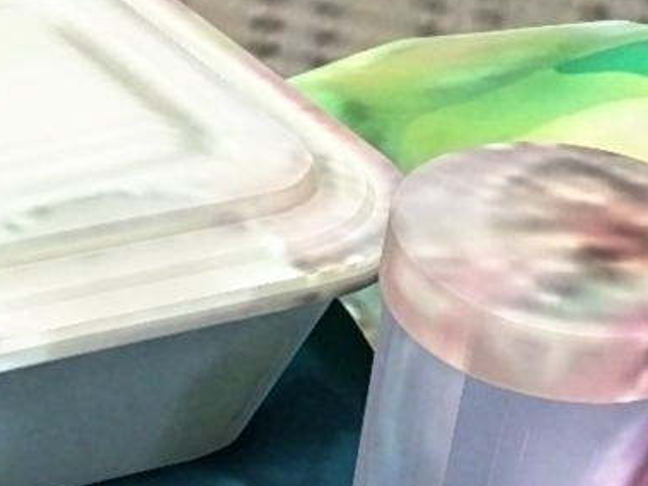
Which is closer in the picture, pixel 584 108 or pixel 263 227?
pixel 263 227

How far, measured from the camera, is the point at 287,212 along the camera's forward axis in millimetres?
641

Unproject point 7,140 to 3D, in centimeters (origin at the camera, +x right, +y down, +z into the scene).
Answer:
(-5.6, -1.8, 64.5)

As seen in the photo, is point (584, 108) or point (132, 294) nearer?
point (132, 294)

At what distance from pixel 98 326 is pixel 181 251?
2.6 centimetres

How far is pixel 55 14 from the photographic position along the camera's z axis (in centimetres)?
69.0

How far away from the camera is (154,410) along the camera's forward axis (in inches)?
25.35

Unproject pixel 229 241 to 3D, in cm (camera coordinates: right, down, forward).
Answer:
(-1.6, 0.0, 63.0)

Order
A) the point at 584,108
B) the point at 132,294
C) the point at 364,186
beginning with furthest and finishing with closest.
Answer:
1. the point at 584,108
2. the point at 364,186
3. the point at 132,294

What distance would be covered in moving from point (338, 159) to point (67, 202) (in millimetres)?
60

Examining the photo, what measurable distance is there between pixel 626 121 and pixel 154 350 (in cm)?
14.3

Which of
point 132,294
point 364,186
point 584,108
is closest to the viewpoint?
point 132,294

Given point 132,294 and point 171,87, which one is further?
point 171,87

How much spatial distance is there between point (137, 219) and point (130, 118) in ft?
0.129

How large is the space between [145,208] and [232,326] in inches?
1.05

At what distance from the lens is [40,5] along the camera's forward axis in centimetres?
69.3

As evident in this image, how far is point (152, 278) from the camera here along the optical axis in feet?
2.026

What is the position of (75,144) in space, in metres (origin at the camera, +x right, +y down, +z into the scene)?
(-0.044, -0.017, 0.647)

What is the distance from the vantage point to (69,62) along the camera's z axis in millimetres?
675

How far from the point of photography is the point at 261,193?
63.7 cm

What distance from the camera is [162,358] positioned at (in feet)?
2.074

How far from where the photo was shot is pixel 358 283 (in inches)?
25.01
